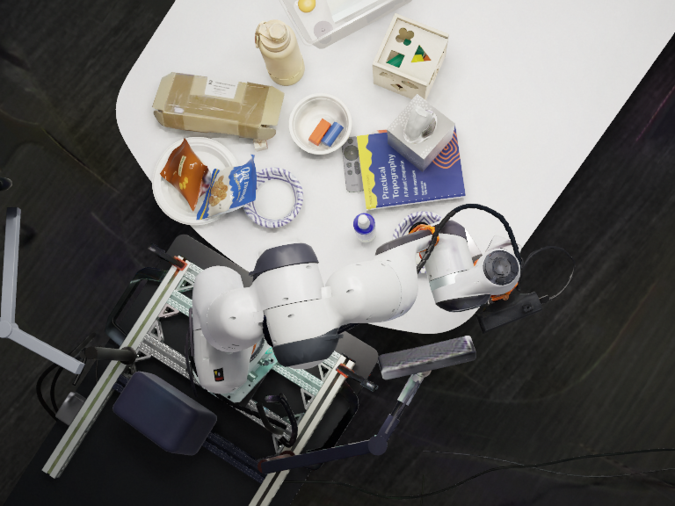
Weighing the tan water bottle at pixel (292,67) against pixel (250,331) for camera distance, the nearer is pixel (250,331).
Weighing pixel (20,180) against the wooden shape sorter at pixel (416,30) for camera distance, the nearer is the wooden shape sorter at pixel (416,30).
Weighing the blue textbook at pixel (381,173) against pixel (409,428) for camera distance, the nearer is the blue textbook at pixel (381,173).
